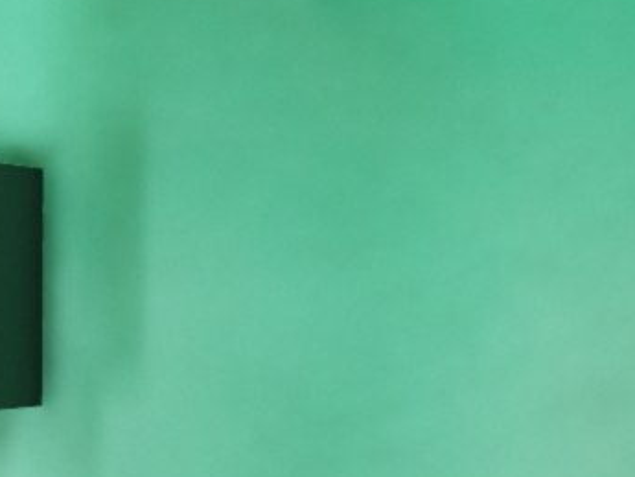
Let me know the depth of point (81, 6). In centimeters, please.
Roughly 16.5cm from the viewpoint.
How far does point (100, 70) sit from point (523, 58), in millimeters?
About 71mm, straight-line.
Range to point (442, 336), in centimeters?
Around 12.8cm.
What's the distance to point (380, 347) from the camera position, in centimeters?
Estimated at 13.2cm.
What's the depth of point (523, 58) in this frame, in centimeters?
That's 12.4cm.
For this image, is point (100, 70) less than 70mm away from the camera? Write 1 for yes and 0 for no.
0
